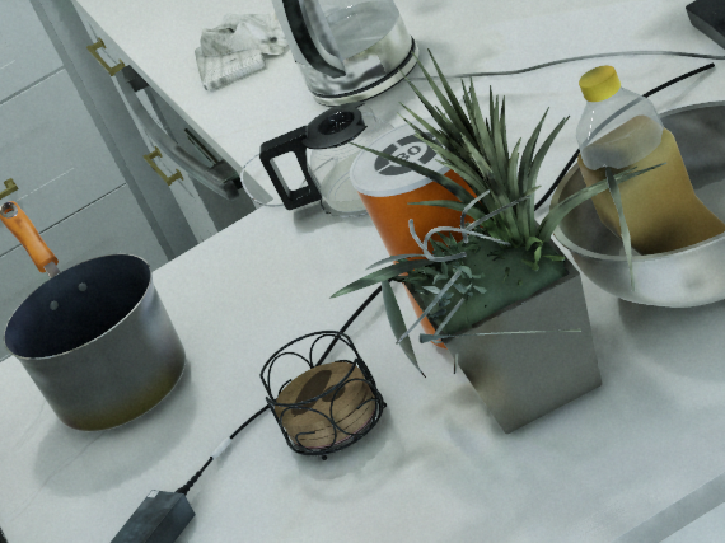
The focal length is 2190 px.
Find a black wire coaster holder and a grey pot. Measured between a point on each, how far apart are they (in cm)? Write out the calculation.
Black wire coaster holder: pixel (323, 454), depth ~ 230.3 cm
Grey pot: pixel (76, 352), depth ~ 245.9 cm
Difference in the image plane ~ 29.0 cm
Depth difference = 245.9 - 230.3 = 15.6 cm
Straight-line distance = sqrt(difference in the image plane**2 + depth difference**2) = sqrt(29.0**2 + 15.6**2) = 32.9 cm
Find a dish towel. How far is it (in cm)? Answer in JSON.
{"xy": [246, 29], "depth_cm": 318.4}
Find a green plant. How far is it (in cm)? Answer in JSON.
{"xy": [481, 293], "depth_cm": 213.2}
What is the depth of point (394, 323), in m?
2.235
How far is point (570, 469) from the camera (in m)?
2.126
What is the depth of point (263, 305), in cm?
262.0
